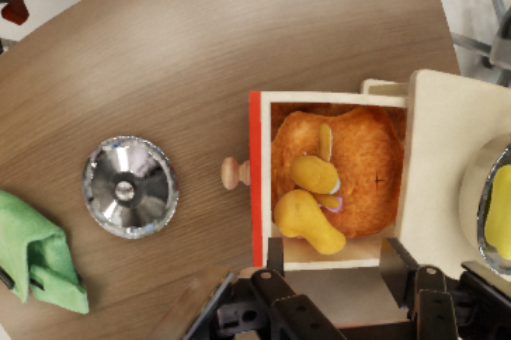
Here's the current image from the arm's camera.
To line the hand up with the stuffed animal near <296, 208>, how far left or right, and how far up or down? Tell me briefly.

1.6 cm to the left and 1.2 cm up.

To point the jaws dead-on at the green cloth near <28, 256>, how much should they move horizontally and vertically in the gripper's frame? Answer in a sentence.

The in-plane displacement from the gripper axis to the green cloth near <28, 256> amounts to 30.1 cm to the left and 6.0 cm down.

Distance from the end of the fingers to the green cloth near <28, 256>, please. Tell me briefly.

roughly 32.4 cm

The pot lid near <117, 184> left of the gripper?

Yes.

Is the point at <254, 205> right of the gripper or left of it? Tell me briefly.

Left!

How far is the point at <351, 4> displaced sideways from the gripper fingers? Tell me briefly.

Roughly 3.9 cm to the right for the point at <351, 4>.

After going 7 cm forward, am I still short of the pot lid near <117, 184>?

Yes.

